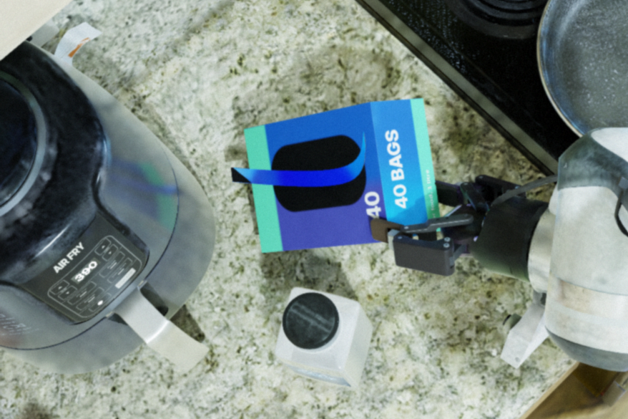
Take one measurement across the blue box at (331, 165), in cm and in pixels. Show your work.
Physical span ≈ 13.5 cm
Endpoints: (323, 111), (343, 245)
Span in the image = √((343 - 323)² + (245 - 111)²) = 135 px
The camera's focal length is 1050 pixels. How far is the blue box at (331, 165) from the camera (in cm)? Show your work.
Distance from the camera = focal length × physical span / span in the image = 1050 × 13.5 / 135 = 105.0 cm
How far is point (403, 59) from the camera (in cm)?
125.9
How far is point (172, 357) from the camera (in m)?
1.06
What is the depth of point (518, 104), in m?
1.17
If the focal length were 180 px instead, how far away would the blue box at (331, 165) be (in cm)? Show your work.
Distance from the camera = focal length × physical span / span in the image = 180 × 13.5 / 135 = 18.0 cm
